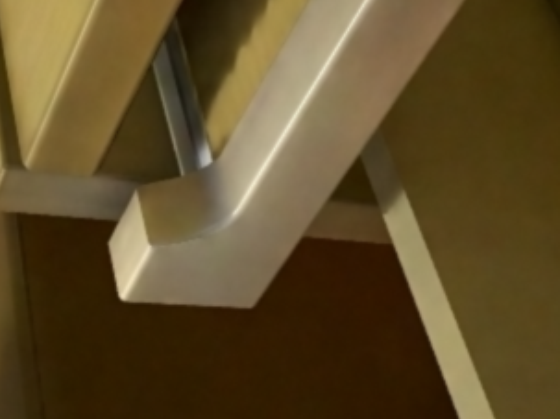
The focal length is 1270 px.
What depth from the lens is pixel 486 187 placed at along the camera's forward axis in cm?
33.4

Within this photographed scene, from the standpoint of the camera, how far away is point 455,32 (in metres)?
0.377

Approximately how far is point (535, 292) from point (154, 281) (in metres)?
0.093

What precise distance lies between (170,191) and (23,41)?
53 millimetres

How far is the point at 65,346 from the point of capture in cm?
41.8

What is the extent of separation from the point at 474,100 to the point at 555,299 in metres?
0.069

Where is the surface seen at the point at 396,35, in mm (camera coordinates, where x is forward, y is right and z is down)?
(257, 23, -35)

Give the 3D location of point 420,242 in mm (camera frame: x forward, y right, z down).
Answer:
(310, 34, 8)

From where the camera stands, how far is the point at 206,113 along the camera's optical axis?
320mm

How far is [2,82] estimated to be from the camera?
31.8cm

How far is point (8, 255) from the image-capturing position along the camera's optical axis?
0.439 metres

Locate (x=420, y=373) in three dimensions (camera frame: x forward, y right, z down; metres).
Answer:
(0.479, 0.053, 0.062)

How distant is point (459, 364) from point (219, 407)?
0.503ft

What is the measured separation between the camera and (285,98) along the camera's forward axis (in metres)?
0.273

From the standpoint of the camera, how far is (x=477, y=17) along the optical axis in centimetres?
38.8

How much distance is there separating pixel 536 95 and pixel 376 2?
0.453 ft

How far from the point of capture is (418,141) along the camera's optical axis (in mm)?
334

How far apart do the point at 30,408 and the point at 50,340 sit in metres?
0.024
